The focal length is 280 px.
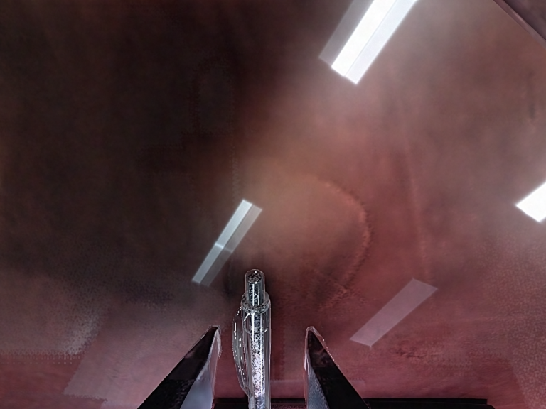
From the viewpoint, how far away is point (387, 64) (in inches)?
2.43

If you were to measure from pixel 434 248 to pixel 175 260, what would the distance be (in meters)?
0.084

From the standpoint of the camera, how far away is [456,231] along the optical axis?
0.279ft

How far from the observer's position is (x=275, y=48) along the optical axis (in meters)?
0.061

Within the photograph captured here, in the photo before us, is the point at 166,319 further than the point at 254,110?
Yes

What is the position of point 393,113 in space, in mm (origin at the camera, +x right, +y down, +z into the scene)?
(29, -22, 67)

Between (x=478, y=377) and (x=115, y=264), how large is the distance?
16.1 centimetres

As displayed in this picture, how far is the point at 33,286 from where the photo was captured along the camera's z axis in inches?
4.17

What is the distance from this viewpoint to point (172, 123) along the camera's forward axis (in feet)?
0.232

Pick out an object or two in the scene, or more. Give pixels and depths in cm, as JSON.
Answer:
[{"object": "pen", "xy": [257, 358], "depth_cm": 10.2}]

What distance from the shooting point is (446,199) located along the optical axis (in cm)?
7.9

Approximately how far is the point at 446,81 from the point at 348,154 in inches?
1.02

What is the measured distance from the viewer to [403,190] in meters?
0.078

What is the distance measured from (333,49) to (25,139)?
0.264 ft

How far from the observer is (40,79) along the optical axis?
66 mm

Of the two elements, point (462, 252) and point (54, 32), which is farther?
point (462, 252)

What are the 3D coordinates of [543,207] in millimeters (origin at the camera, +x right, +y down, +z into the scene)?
(76, 1, 80)
